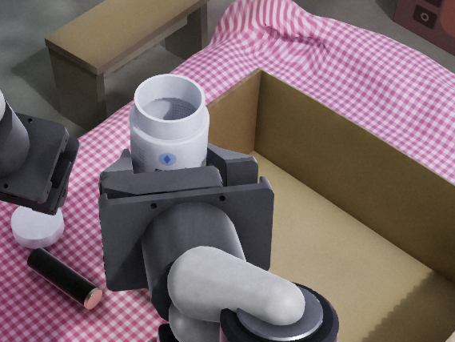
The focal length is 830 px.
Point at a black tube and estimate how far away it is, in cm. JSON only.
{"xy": [89, 290], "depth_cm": 72.3}
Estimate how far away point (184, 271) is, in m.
0.431
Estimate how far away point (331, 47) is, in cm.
91.7
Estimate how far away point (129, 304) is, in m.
0.739
